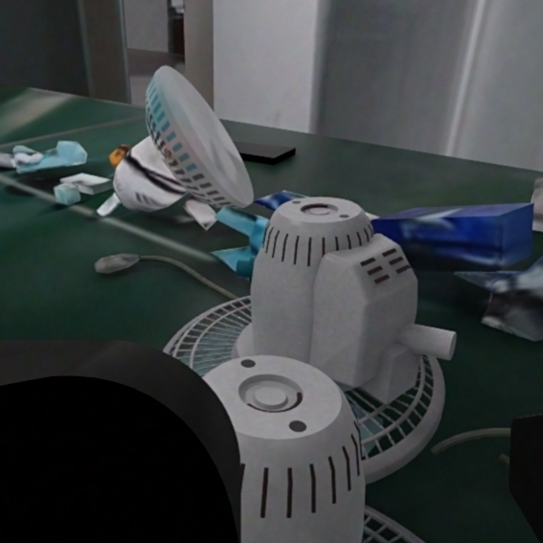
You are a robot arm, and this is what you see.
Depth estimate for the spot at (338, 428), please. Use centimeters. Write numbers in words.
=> Nineteen centimetres
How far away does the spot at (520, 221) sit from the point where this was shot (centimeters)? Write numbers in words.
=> Sixty-one centimetres
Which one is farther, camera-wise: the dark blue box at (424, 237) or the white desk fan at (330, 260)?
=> The dark blue box
